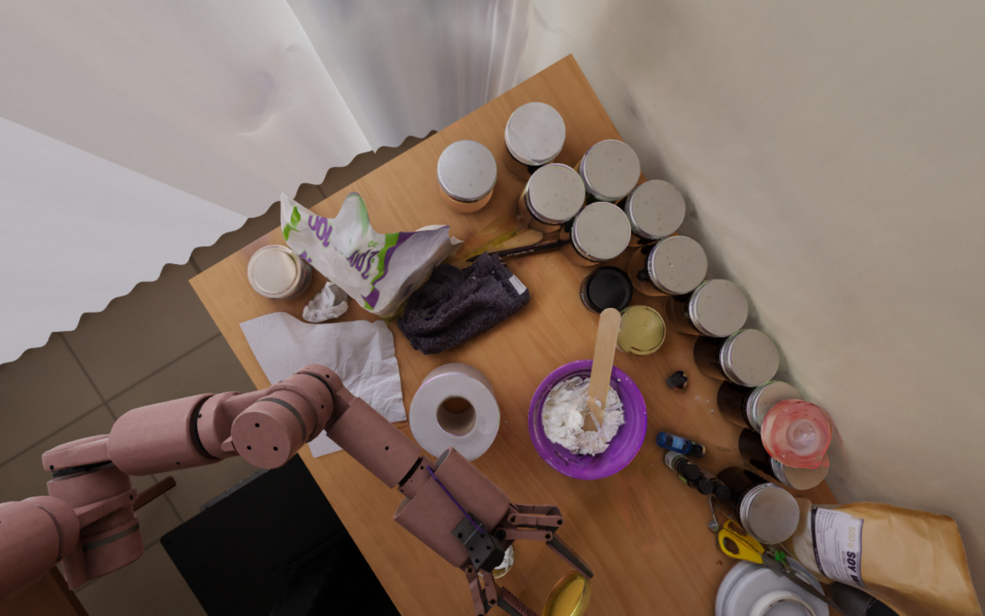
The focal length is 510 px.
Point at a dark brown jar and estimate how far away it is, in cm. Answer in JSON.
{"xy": [742, 482], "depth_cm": 69.4}
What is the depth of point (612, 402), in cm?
71.0
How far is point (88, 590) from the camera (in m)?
1.411
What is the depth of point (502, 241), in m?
0.727
